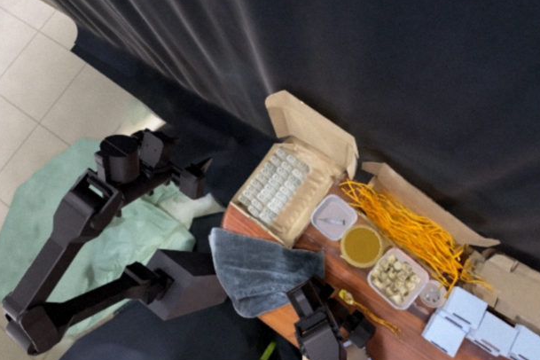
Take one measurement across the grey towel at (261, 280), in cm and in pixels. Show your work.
True size ≈ 20.0 cm
Opposite edges: (253, 317), (270, 241)
Apparent size = sqrt((270 - 253)^2 + (317 - 241)^2) = 78 px
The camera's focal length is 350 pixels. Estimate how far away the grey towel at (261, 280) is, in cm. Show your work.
Distance = focal length * true size / apparent size = 350 * 20.0 / 78 = 89.7 cm
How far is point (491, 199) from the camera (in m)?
0.752
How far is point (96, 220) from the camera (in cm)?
55.9
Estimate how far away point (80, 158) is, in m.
1.697
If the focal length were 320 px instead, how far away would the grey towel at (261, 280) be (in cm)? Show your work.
Distance = focal length * true size / apparent size = 320 * 20.0 / 78 = 82.1 cm
